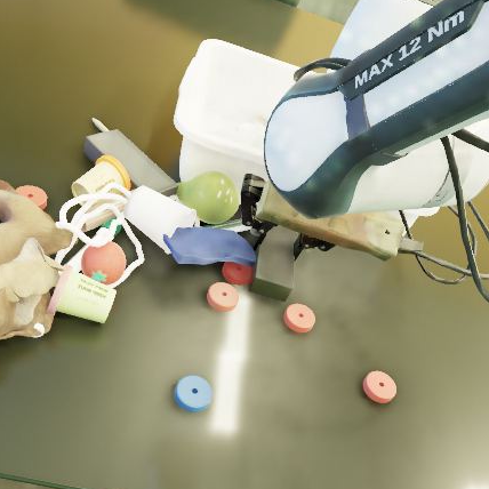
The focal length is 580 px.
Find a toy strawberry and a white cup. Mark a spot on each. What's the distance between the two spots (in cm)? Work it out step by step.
Toy strawberry: at (102, 262), depth ≈ 58.6 cm
White cup: at (142, 201), depth ≈ 63.9 cm
Gap in the image plane ≈ 7.8 cm
Depth gap = 63.9 − 58.6 = 5.3 cm
Total distance = √(gap in the image plane² + depth gap²) = √(7.8² + 5.3²) = 9.4 cm
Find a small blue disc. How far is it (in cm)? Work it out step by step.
Pixel: (198, 389)
Edges: (174, 394), (212, 394)
Apparent span = 212 − 174 = 38 px
True span ≈ 3.7 cm
Depth = focal length × true span ÷ apparent span = 580 × 3.7 ÷ 38 = 56.5 cm
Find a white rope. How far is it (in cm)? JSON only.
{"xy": [91, 198], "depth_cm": 61.0}
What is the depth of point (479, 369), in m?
0.718
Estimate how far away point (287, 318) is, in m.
0.661
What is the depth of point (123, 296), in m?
0.621
